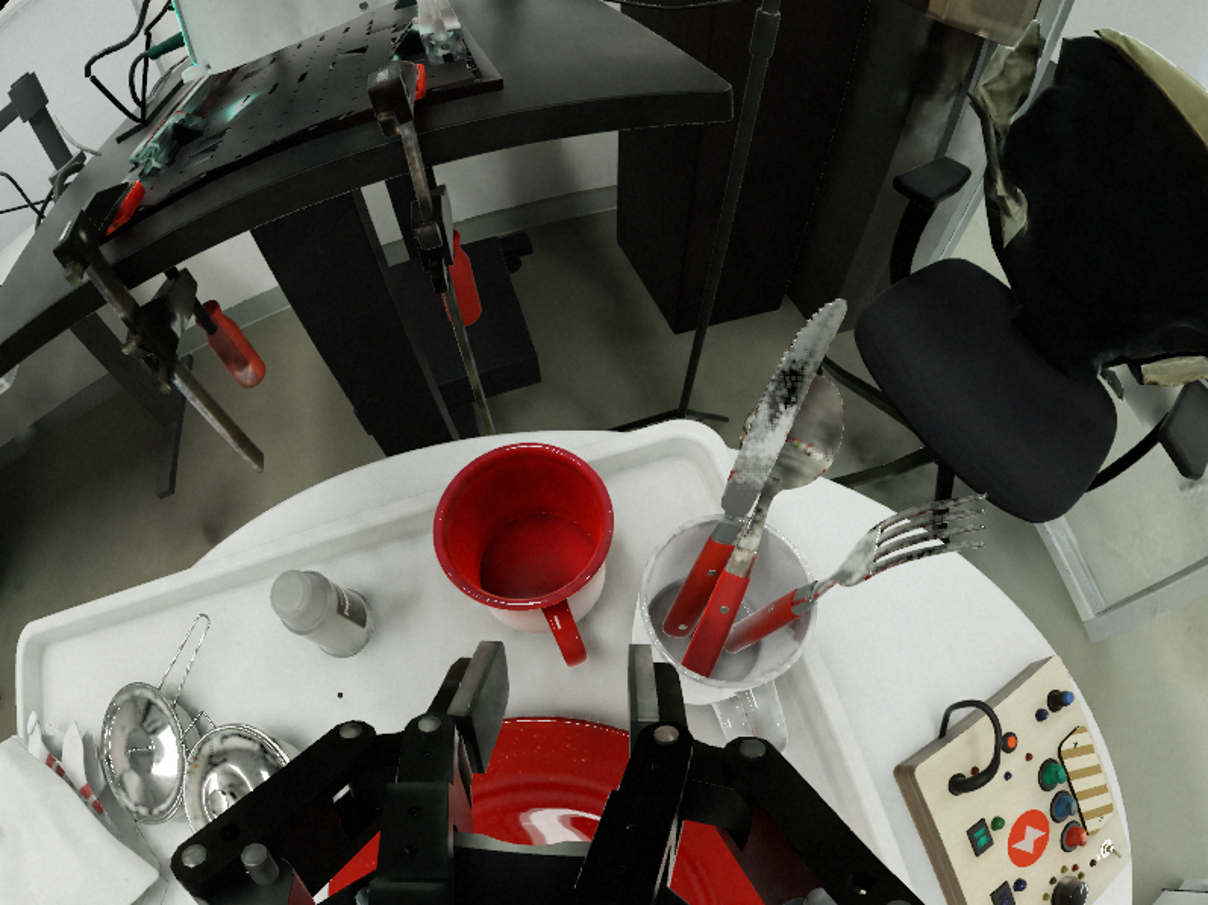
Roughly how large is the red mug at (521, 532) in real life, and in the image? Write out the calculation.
True span ≈ 10.2 cm
Endpoints: (503, 622), (541, 442)
Span in pixels = √((541 - 503)² + (622 - 442)²) = 184 px
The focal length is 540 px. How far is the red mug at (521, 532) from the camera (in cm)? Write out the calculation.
Distance from the camera = focal length × true span / span in pixels = 540 × 10.2 / 184 = 29.9 cm
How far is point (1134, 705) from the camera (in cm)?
92.0
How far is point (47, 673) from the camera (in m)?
0.264
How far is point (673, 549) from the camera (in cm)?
26.1
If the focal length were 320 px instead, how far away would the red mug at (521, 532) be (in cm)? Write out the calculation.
Distance from the camera = focal length × true span / span in pixels = 320 × 10.2 / 184 = 17.7 cm
